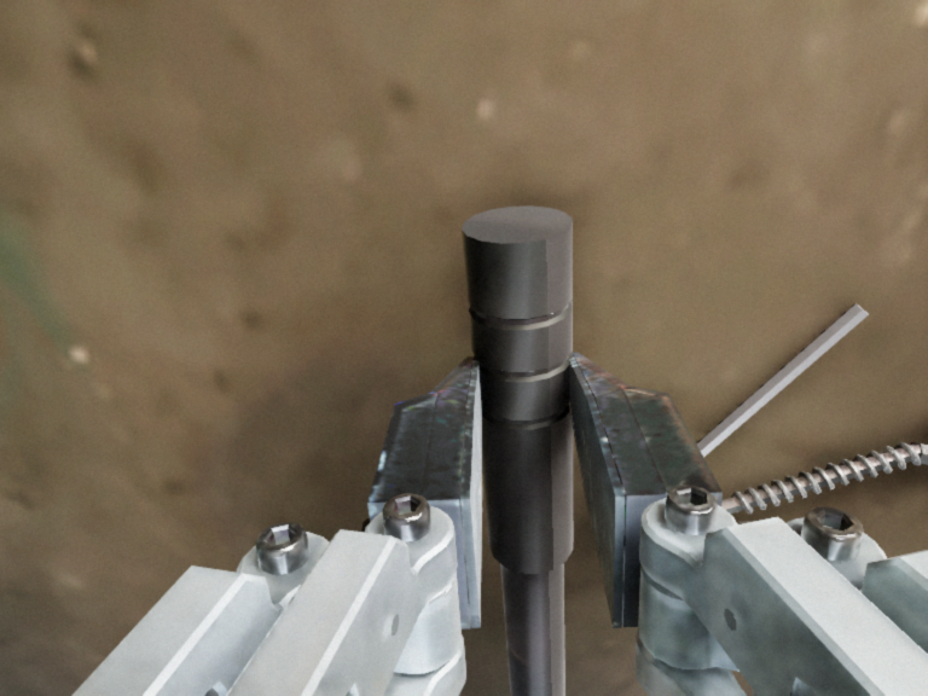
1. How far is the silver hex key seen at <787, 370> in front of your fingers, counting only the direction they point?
I'd say 0.024 m.
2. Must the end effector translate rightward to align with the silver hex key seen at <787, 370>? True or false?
true
